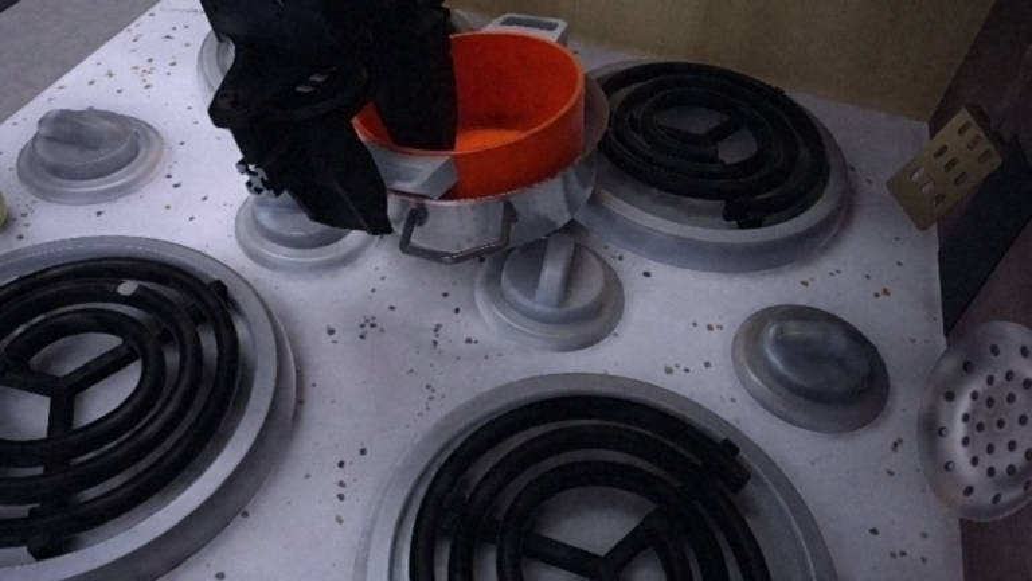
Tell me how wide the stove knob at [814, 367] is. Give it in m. 0.036 meters or so.
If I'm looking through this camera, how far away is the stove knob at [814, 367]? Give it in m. Estimated at 0.275 meters.
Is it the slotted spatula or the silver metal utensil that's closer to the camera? The nearer one is the silver metal utensil.
